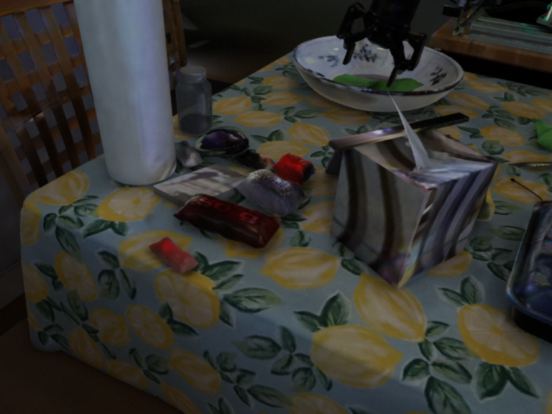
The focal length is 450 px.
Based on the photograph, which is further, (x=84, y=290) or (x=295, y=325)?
(x=84, y=290)

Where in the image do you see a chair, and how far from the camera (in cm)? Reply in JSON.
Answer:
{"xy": [46, 138], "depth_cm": 100.3}

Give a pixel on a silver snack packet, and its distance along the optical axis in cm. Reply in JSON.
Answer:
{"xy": [286, 200], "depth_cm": 56.1}

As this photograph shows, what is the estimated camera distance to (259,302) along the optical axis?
46.6 cm

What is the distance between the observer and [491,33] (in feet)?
3.516

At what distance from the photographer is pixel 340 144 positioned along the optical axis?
472 mm

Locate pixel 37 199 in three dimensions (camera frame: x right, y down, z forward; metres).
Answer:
(-0.312, -0.010, 0.587)

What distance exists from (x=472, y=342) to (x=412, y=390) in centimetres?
8.6

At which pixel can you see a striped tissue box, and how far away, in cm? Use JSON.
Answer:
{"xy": [398, 207], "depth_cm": 44.9}

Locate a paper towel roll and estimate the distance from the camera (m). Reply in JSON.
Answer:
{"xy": [127, 125], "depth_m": 0.568}

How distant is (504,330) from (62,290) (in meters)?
0.549

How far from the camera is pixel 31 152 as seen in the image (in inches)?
38.19

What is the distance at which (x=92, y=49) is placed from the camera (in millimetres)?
519

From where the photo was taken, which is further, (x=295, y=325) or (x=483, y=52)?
(x=483, y=52)

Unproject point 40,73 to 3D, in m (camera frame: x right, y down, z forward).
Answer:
(-0.510, -0.289, 0.970)

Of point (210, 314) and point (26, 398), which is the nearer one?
point (210, 314)

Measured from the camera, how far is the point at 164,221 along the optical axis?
564 millimetres

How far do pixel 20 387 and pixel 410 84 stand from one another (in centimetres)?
83.9

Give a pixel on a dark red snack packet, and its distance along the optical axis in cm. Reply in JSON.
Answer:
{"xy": [222, 215], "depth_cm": 53.4}

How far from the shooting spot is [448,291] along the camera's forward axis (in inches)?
19.44

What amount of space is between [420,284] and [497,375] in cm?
12.0

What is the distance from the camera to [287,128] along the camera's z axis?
79.2 cm
